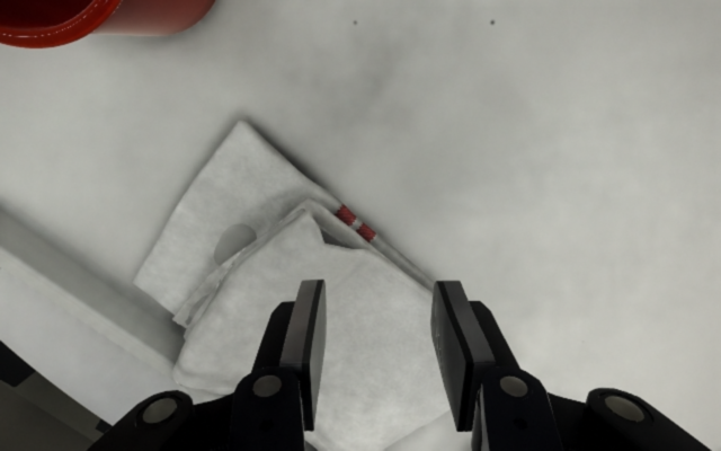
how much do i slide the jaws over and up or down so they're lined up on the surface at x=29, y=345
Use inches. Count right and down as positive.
(-9.9, 5.1)
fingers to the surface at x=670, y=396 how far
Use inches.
9.8
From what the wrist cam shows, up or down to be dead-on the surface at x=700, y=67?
up
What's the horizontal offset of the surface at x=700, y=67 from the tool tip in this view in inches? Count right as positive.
5.9
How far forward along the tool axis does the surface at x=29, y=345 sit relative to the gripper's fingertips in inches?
5.2
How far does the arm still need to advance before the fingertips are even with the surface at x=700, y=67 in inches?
3.7
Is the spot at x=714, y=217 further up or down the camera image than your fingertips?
up
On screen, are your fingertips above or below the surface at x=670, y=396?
above
